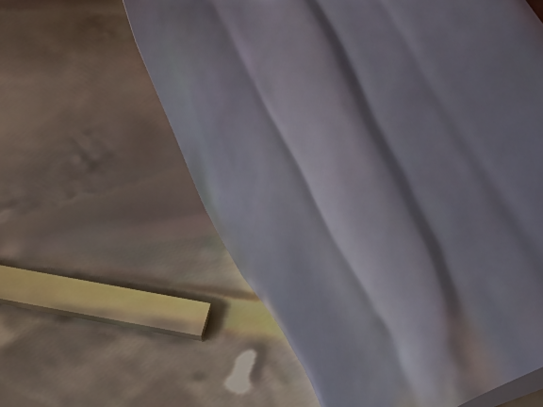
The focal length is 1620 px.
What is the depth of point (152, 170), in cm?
95.8
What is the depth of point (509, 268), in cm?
81.5
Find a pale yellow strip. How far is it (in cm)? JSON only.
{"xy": [21, 293], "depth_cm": 90.4}
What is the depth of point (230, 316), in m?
0.896
